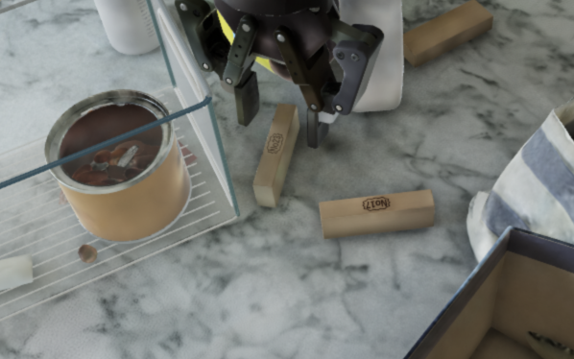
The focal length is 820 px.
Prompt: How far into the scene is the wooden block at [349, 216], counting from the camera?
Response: 20.9 in

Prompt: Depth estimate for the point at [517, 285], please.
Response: 17.6 in

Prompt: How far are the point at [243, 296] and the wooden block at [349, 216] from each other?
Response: 3.4 in

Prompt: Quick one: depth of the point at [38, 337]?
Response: 20.9 in

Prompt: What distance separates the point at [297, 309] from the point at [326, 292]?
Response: 0.9 in

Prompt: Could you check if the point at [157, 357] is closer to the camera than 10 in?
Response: no

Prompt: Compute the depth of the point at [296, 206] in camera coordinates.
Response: 22.5 in

